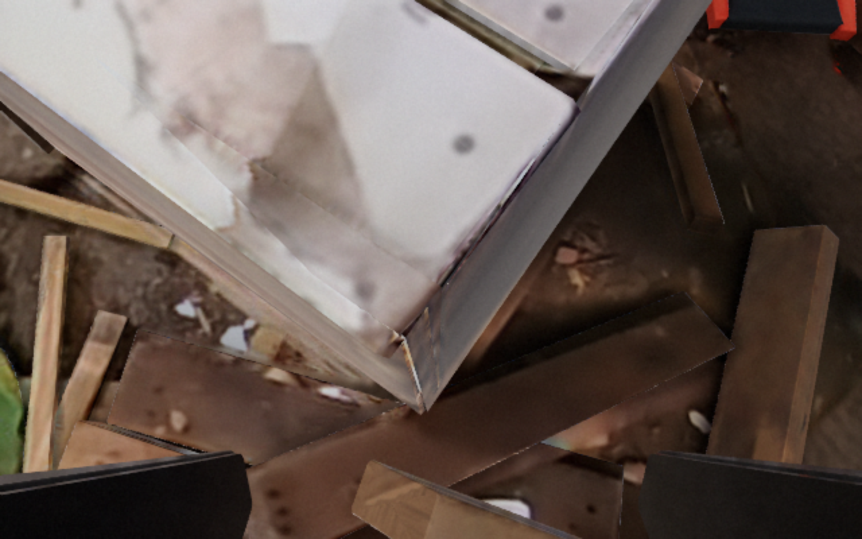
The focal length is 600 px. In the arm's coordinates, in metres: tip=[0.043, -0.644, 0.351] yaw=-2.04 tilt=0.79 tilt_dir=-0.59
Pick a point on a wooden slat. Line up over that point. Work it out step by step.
Wooden slat: pixel (78, 386)
Where the gripper would land: (377, 457)
Gap right in the picture ≈ -0.216 m
Gap up in the picture ≈ 0.048 m
Picture right, in the arm's axes = (cos(yaw), sin(yaw)) = (cos(-2.04), sin(-2.04)) = (-0.452, -0.892)
Picture up, in the arm's axes = (-sin(yaw), cos(yaw)) = (0.892, -0.452)
Move = gap right × picture right + gap up × picture up = -0.216 × (-0.452, -0.892) + 0.048 × (0.892, -0.452) = (0.140, 0.171) m
New position = tip + move = (0.043, -0.644) + (0.140, 0.171) = (0.183, -0.473) m
Length of the move = √(0.140² + 0.171²) = 0.221 m
Lined up already (within 0.02 m)? 0.221 ≥ 0.02, so no
